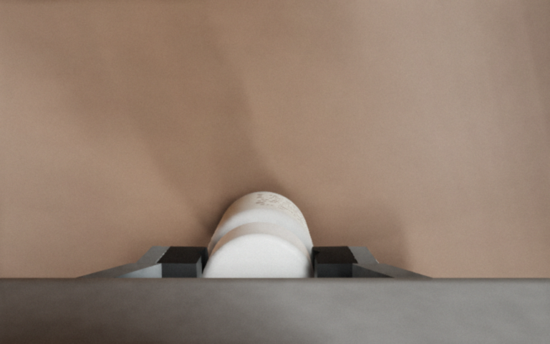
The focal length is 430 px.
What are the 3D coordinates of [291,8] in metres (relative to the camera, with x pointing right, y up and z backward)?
(0.006, 0.059, -0.154)

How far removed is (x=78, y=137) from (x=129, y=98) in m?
0.02

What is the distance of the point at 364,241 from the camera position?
0.16m

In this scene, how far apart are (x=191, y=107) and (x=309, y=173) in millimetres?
51

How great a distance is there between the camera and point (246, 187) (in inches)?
6.35

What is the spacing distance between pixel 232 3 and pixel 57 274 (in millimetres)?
123

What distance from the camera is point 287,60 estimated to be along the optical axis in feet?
0.51

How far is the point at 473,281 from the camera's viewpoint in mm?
64

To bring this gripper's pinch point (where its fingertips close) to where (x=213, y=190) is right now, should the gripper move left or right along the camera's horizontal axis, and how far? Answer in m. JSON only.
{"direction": "left", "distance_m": 0.019}

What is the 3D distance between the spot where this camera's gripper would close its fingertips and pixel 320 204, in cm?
5.1

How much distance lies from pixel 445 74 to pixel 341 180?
54 mm

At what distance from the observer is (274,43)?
6.11 inches

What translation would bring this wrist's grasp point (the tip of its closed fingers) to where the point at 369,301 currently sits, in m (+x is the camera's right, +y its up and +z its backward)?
(0.017, 0.011, 0.063)

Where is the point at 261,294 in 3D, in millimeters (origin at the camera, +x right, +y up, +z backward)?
(-2, -17, -58)

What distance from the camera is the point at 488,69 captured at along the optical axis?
156 mm

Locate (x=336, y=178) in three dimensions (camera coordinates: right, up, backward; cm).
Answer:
(2.3, -0.3, -16.1)

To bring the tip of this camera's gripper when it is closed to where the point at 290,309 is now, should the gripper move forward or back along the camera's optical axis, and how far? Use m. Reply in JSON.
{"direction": "back", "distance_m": 0.066}

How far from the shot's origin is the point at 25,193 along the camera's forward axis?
0.16m

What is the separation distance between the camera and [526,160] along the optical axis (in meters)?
0.16

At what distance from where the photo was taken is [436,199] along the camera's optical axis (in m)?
0.16

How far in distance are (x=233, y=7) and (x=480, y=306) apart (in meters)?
0.13

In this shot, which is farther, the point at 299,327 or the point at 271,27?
the point at 271,27

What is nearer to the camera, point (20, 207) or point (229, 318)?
point (229, 318)

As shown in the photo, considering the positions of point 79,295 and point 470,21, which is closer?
point 79,295

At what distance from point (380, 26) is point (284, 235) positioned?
0.09m
